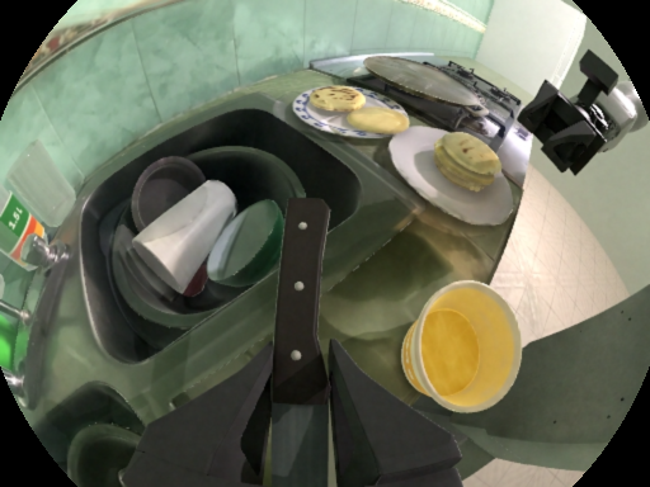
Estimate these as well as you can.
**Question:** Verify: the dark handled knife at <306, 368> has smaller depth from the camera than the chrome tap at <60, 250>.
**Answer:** yes

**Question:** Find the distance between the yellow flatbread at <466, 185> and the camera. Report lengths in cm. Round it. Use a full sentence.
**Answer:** The yellow flatbread at <466, 185> has a depth from the camera of 30 centimetres.

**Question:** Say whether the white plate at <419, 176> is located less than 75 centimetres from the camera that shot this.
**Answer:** yes

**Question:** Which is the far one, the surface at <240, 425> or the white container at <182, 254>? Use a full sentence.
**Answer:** In this photo, of the surface at <240, 425> and the white container at <182, 254>, the more distant one is the white container at <182, 254>.

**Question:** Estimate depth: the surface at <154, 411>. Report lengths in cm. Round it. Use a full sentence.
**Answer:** From the viewpoint of this photo, the surface at <154, 411> is 14 centimetres away.

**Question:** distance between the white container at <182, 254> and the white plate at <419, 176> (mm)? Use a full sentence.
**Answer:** The distance of the white container at <182, 254> from the white plate at <419, 176> is about 348 millimetres.

